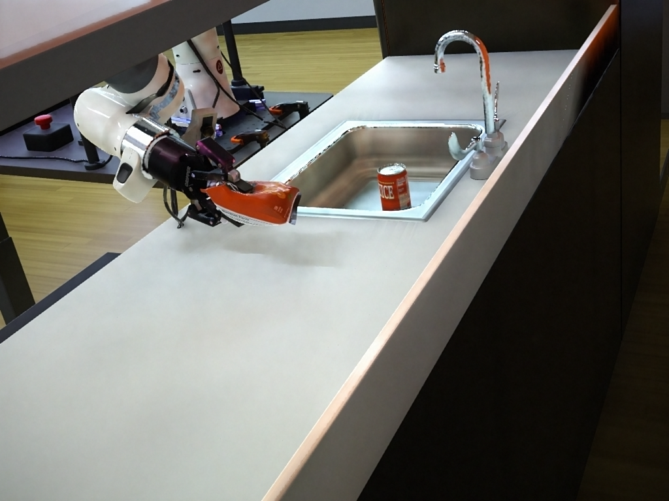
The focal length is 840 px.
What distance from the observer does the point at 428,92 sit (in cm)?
195.4

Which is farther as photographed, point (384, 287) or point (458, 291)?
point (384, 287)

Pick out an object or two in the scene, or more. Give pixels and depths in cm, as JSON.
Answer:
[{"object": "orange chip bag", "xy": [257, 211], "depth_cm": 120.9}, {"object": "faucet handle", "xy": [462, 153], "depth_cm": 138.8}, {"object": "faucet spout", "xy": [438, 65], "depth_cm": 145.7}, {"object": "red can", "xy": [393, 181], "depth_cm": 155.5}]

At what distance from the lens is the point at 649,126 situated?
2.685 meters

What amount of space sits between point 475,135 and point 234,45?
2.537ft

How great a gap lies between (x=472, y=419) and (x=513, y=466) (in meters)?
0.278

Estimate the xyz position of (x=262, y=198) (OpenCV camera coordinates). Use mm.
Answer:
(-105, -75, 1211)

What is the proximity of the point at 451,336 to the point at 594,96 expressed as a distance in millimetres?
962

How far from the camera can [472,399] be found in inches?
44.22

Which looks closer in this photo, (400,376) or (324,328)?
(400,376)

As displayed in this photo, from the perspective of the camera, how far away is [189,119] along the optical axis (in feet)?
6.546

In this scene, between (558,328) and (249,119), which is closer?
(558,328)

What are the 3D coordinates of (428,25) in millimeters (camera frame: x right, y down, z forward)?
(252, -601, 2225)

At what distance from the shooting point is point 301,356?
1034 millimetres

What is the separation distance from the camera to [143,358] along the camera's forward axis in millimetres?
1088

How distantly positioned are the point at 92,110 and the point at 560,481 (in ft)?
3.864

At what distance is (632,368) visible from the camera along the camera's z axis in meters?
2.313

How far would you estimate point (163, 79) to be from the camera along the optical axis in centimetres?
131.6
